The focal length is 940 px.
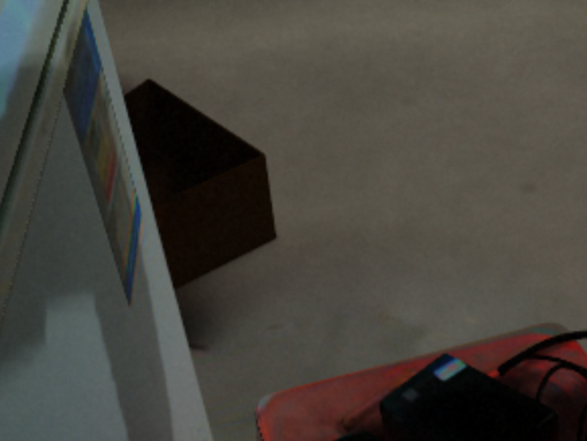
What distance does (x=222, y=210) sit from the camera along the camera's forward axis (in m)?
1.461

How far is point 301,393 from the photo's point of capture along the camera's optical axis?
0.719m

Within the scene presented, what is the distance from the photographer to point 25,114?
1.334 ft

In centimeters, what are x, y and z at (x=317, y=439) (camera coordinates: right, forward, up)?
(1.8, 68.4, -16.0)

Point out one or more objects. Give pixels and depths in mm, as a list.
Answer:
- black electronics [437,429]: 629 mm

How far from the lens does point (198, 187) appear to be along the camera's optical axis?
140.7cm

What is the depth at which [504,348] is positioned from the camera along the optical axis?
73.8 cm

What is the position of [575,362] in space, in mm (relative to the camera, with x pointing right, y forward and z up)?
(215, 726, -109)

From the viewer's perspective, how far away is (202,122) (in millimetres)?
1576

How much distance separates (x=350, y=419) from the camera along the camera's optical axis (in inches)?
27.39

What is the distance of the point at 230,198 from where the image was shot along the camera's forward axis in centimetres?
145.7
